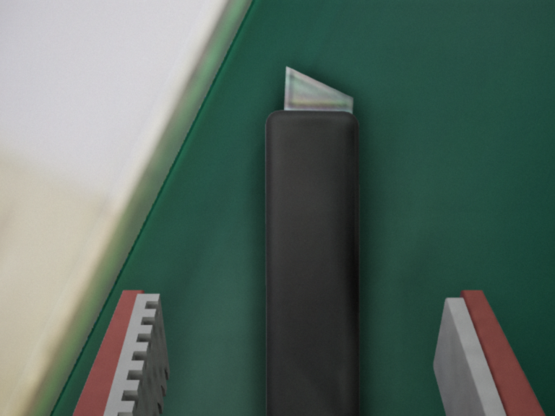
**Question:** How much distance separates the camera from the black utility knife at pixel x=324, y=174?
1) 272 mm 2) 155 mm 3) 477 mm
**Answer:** 2) 155 mm

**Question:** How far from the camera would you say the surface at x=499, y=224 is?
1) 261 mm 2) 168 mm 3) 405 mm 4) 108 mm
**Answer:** 2) 168 mm

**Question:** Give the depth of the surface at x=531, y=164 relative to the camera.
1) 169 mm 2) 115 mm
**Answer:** 1) 169 mm

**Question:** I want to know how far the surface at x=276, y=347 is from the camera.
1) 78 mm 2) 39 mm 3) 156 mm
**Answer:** 3) 156 mm

